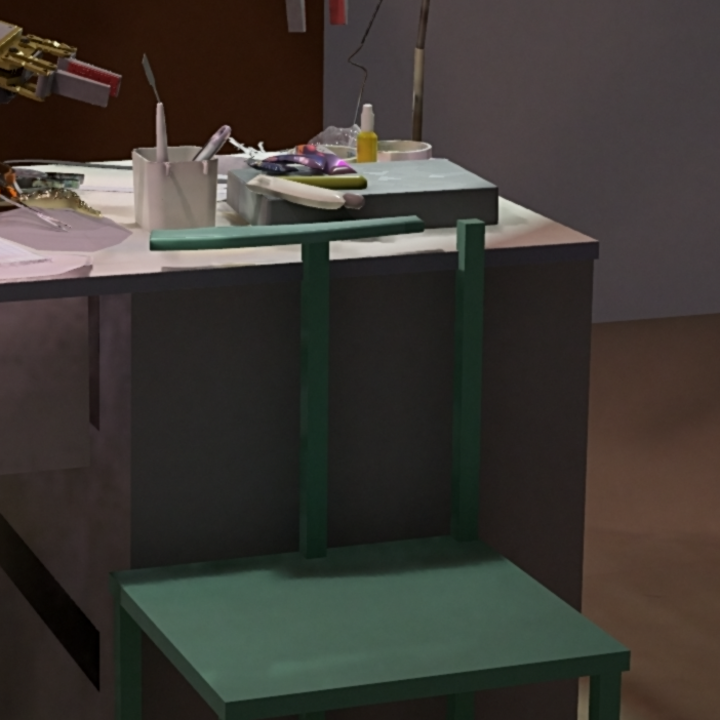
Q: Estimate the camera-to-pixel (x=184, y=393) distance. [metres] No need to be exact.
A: around 2.7 m
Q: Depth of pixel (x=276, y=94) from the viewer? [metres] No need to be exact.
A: around 5.3 m
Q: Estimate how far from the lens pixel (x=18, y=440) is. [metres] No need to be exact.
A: around 2.8 m
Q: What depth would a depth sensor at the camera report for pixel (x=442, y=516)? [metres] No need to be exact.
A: around 2.9 m
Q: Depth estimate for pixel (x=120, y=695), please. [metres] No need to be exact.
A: around 2.8 m
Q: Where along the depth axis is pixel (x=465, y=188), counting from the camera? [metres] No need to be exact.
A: around 2.9 m
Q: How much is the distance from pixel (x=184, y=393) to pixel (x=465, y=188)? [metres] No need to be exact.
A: around 0.4 m
